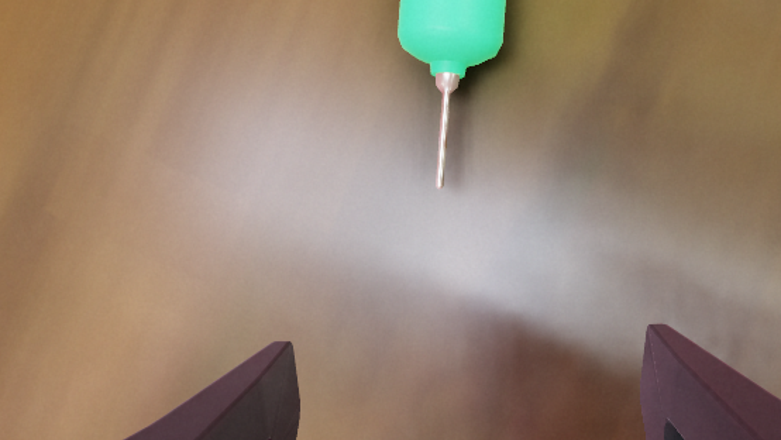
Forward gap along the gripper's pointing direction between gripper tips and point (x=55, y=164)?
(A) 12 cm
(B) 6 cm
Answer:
(A)
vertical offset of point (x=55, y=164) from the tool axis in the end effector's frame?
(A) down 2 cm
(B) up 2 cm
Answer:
(A)
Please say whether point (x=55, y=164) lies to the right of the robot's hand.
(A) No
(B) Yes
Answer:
(A)
